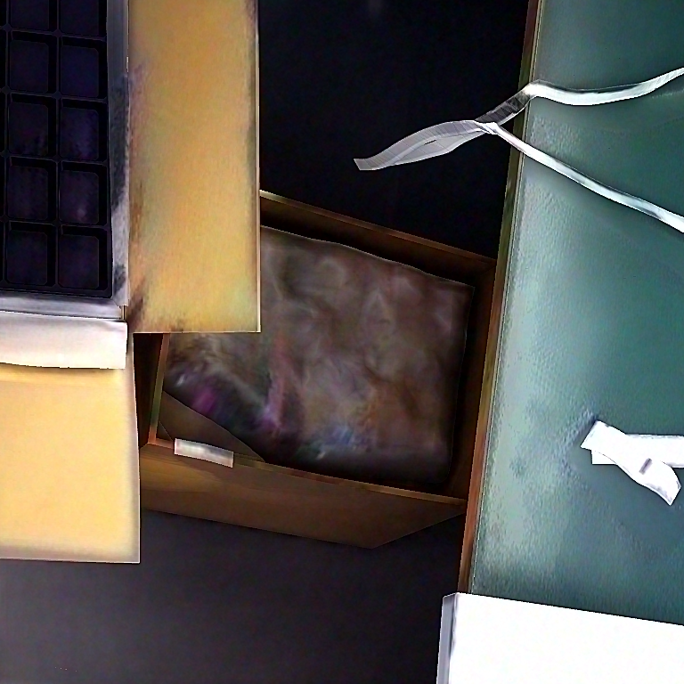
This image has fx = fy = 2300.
> Can you tell how much farther the camera is from the surface at (90, 15) than from the crumpled white strip at pixel (648, 467)? Use m.
0.43 m, approximately.
> What's the depth of the strap at pixel (400, 146) in this frame? Use m.
The depth is 2.11 m.
> i need the depth for the surface at (184, 420)
Use m.
Its depth is about 2.35 m.
> camera distance: the surface at (358, 456) less than the surface at (587, 440)? Yes or no?
no
